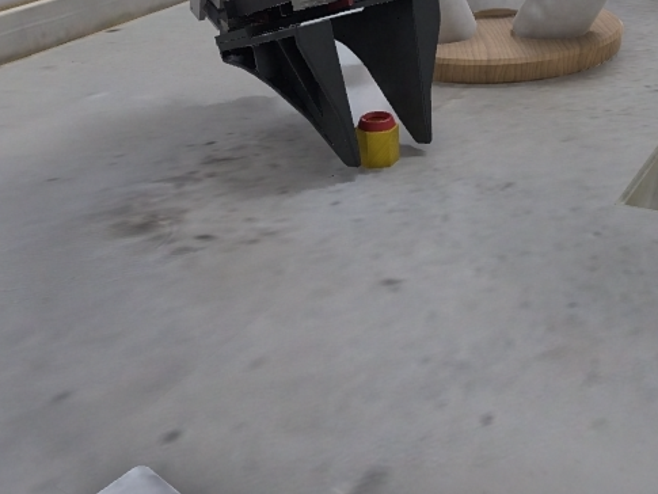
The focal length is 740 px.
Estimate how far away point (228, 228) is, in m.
0.374
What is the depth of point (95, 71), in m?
0.650
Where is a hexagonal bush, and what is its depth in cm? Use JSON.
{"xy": [377, 151], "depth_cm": 41.2}
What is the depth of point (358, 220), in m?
0.368
